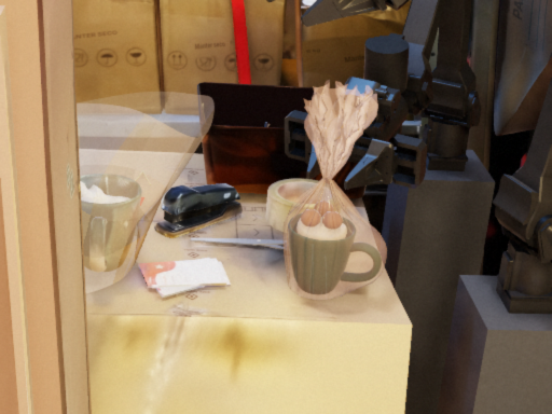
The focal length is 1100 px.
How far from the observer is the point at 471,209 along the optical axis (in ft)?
5.839

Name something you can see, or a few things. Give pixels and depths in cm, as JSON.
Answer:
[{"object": "red ribbon", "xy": [238, 35], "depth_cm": 203.7}, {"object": "black stapler", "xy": [205, 202], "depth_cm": 151.4}, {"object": "clear cellophane wrapped gift", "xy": [328, 249], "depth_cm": 131.6}, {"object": "scissors", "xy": [273, 244], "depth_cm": 148.0}]

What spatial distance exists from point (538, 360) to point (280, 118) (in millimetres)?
620

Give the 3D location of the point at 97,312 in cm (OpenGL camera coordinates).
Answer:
(-21.1, -12.4, -130.0)

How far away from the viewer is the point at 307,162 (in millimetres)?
1420

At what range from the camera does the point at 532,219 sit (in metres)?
1.302

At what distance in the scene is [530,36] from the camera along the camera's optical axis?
1.882 m

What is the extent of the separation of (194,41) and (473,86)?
57.7 cm

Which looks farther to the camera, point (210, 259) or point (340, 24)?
point (340, 24)

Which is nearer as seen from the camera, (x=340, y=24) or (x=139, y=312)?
(x=139, y=312)

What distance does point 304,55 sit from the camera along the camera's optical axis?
2058mm

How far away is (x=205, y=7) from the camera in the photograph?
2.030 m

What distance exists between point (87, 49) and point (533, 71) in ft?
2.657

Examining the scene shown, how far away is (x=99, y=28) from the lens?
203.6 cm

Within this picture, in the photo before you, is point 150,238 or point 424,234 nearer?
point 150,238

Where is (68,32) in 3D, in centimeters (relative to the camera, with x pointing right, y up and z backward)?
(-18.3, 15.4, -97.3)

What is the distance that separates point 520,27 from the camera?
1925mm

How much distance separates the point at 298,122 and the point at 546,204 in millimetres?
326
